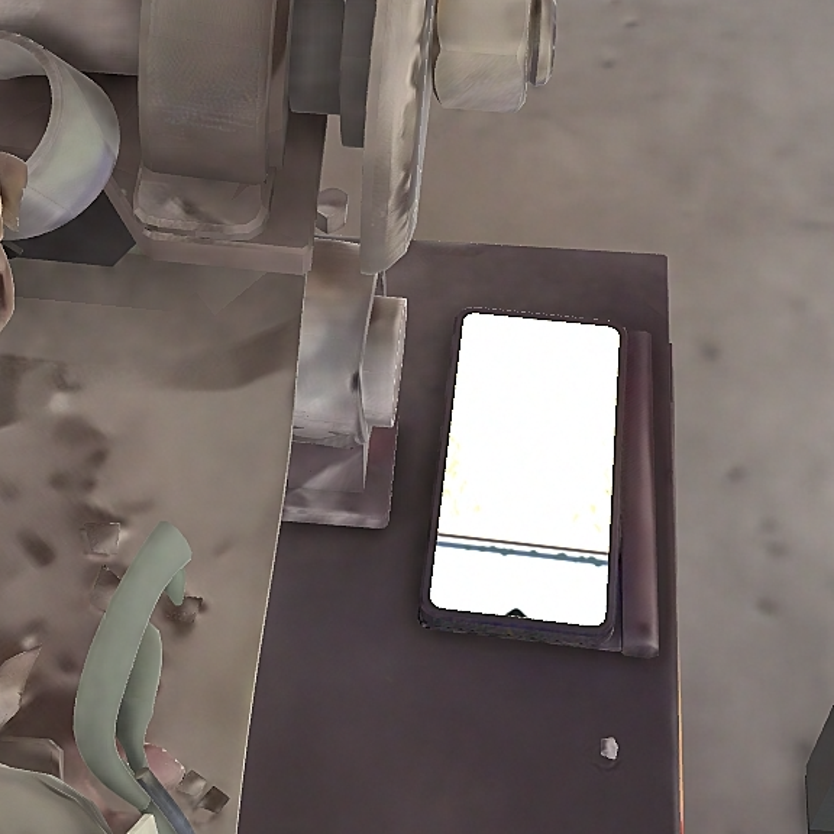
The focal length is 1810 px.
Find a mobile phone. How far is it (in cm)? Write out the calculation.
Position in the image: (536, 387)
Edge pixels: (436, 465), (654, 492)
Size in pixels = sqrt((654 - 436)^2 + (492 - 465)^2) = 220 px
Real size ≈ 8.9 cm
Depth = focal length * real size / size in pixels = 1810 * 8.9 / 220 = 73.2 cm
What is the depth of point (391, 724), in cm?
68.1
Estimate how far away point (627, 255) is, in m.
0.833
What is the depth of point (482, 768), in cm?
66.9
